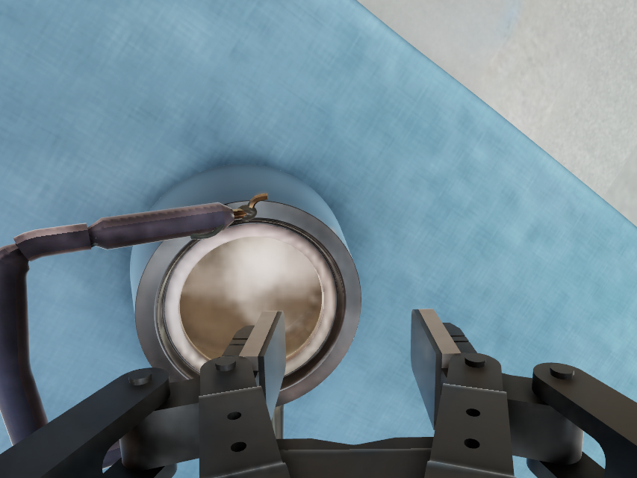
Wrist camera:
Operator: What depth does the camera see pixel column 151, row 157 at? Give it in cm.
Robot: 19.6 centimeters
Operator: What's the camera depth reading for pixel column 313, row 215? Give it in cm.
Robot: 16.1 centimeters
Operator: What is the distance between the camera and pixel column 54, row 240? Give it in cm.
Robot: 12.6 centimeters
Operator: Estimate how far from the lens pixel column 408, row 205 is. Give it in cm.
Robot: 22.6 centimeters
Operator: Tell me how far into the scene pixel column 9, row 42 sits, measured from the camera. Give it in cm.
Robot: 17.7 centimeters
